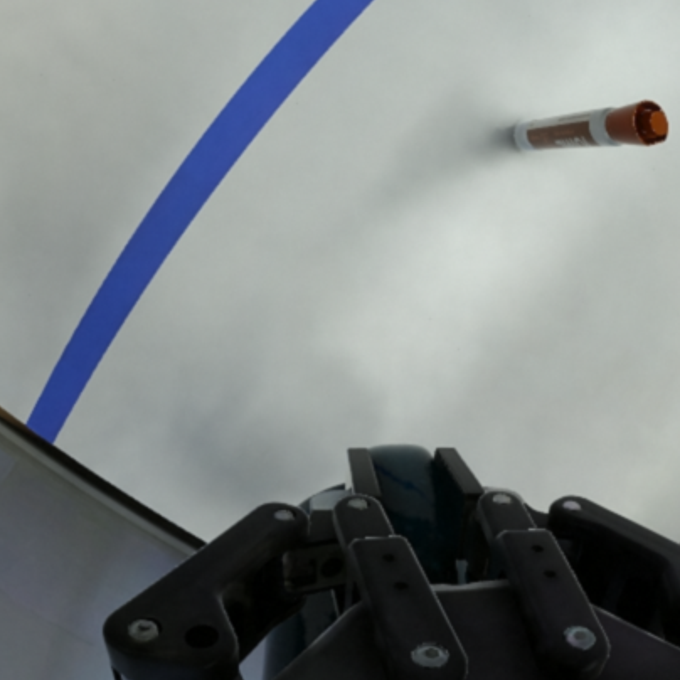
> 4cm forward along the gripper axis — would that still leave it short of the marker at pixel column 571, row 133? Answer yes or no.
yes
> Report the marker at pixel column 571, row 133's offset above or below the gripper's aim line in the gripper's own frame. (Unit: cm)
up 13.5cm
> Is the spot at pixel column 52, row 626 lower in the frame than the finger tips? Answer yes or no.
yes
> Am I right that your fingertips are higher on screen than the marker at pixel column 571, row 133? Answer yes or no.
no
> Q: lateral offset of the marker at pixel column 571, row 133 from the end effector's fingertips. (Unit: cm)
right 8.8cm
